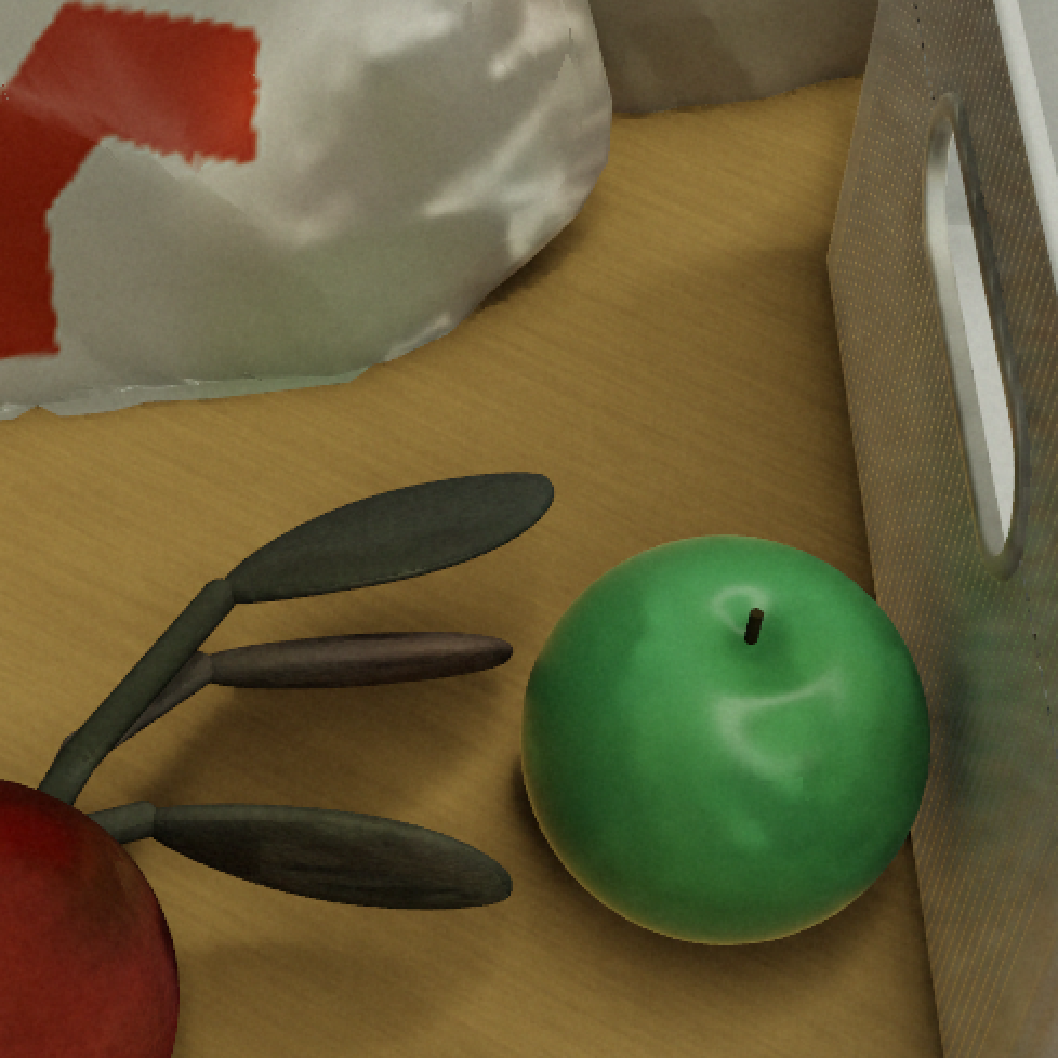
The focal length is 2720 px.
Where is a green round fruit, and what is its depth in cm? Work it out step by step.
Position in the image: (775, 678)
Edge pixels: (579, 594), (869, 884)
Span in pixels = sqrt((869 - 579)**2 + (884 - 594)**2) = 410 px
Real span ~ 7.6 cm
Distance from the camera = focal length * real span / span in pixels = 2720 * 7.6 / 410 = 50.4 cm
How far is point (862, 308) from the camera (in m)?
0.612
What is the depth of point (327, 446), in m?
0.615
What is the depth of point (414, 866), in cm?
49.1
